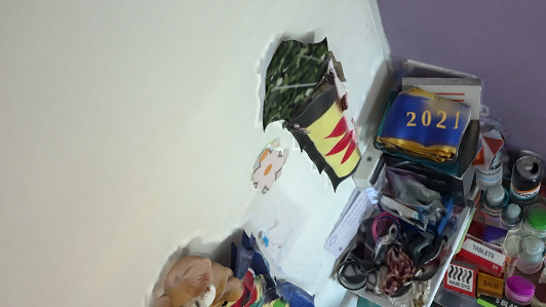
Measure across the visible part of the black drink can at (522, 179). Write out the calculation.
Physical size ≈ 6.0 cm
Endpoints: (512, 177), (540, 184)
Size in the image = sqrt((540 - 512)^2 + (184 - 177)^2) = 29 px
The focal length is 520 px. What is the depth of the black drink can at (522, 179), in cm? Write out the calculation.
Distance from the camera = focal length * physical size / size in the image = 520 * 6.0 / 29 = 107.6 cm
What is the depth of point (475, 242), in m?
1.19
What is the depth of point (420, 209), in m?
1.07
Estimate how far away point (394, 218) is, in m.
1.16
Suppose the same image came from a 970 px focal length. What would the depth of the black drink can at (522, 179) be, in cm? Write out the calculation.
Distance from the camera = focal length * physical size / size in the image = 970 * 6.0 / 29 = 200.7 cm
